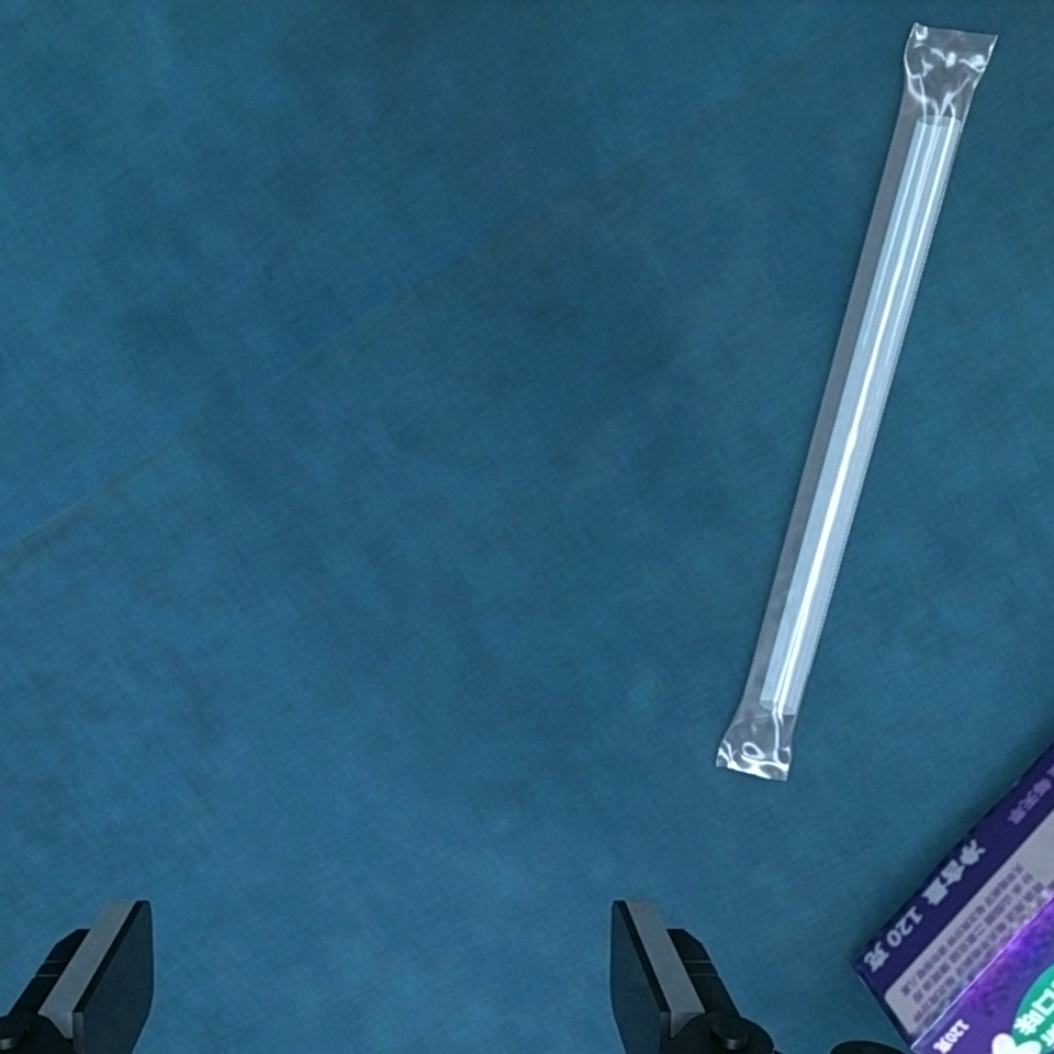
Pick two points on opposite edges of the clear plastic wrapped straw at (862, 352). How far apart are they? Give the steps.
True span ≈ 22.9 cm
Endpoints: (744, 771), (954, 29)
Apparent span = √((954 − 744)² + (771 − 29)²) = 771 px
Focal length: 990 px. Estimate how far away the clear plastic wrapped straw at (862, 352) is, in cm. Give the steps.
Distance from the camera = focal length × true span ÷ apparent span = 990 × 22.9 ÷ 771 = 29.4 cm
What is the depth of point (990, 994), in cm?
30.2
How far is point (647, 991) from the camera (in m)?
0.155
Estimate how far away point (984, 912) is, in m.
0.312
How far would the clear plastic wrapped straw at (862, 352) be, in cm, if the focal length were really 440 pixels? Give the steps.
Distance from the camera = focal length × true span ÷ apparent span = 440 × 22.9 ÷ 771 = 13.1 cm
